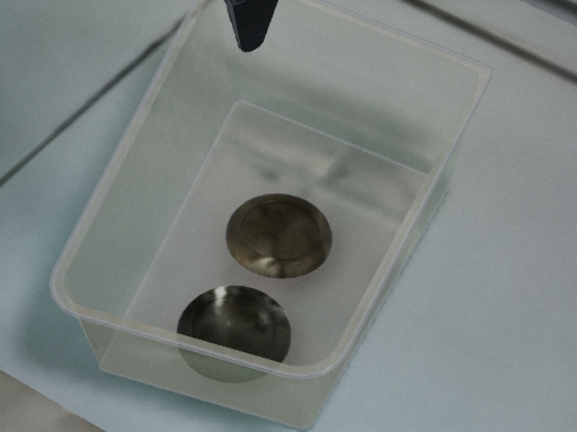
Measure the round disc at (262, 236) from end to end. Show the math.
True size ≈ 4.3 cm
Edge pixels: (225, 236), (332, 236)
Size in the image = 332 - 225 = 107 px
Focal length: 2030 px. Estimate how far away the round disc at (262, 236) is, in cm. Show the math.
Depth = focal length * true size / size in the image = 2030 * 4.3 / 107 = 81.6 cm
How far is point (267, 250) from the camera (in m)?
0.801
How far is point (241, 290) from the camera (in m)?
0.786
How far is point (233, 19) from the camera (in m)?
0.646
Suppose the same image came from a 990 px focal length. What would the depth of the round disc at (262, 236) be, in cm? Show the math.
Depth = focal length * true size / size in the image = 990 * 4.3 / 107 = 39.8 cm
